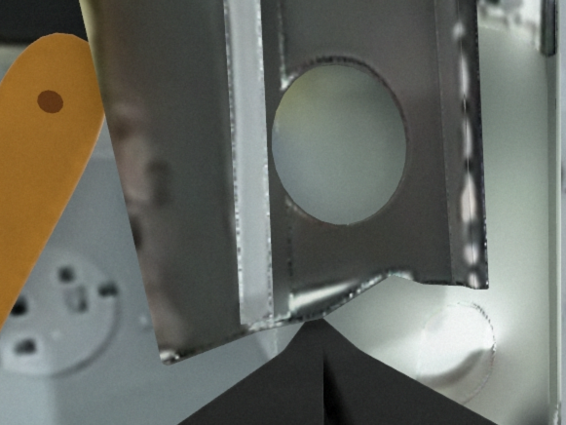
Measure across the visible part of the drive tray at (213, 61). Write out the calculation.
Physical size ≈ 8.5 cm
Opposite edges: (121, 183), (481, 101)
Apparent size = √((481 − 121)² + (183 − 101)²) = 369 px
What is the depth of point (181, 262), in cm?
8.0
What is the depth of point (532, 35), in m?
0.123
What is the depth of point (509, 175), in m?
0.126
